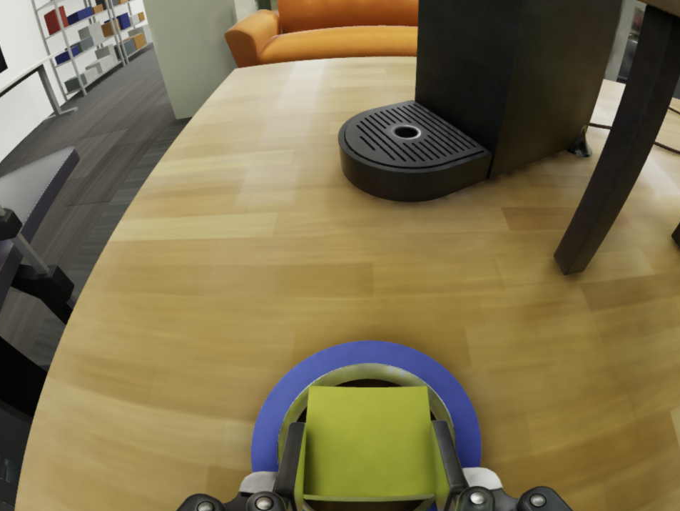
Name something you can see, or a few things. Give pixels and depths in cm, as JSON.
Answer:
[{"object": "dark brown stand", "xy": [642, 118], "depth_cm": 10.8}, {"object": "smiley face block", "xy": [360, 452], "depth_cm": 12.0}, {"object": "drip tray cover plate", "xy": [426, 130], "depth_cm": 27.2}]

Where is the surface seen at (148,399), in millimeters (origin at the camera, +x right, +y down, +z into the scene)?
(-114, 86, 169)

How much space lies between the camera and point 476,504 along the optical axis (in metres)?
0.08

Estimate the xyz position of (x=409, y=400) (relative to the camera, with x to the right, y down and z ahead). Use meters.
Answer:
(0.029, 0.063, 0.136)

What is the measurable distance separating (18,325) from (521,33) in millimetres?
1826

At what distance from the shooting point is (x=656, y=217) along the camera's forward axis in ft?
0.74

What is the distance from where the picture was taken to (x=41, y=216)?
0.30m

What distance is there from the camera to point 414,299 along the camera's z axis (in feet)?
0.67

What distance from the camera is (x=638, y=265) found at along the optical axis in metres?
0.20

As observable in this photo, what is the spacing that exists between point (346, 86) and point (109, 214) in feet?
5.07

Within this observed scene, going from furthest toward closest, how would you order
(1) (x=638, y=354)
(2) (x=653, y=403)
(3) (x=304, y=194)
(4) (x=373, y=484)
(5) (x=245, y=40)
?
1. (5) (x=245, y=40)
2. (3) (x=304, y=194)
3. (1) (x=638, y=354)
4. (2) (x=653, y=403)
5. (4) (x=373, y=484)

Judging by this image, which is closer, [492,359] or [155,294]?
[492,359]

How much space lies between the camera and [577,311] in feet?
0.60

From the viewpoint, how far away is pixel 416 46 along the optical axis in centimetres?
150.3

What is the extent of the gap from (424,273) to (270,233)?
116 mm

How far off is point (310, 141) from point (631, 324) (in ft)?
1.07

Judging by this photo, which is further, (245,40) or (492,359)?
(245,40)

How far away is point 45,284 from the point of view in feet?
0.94
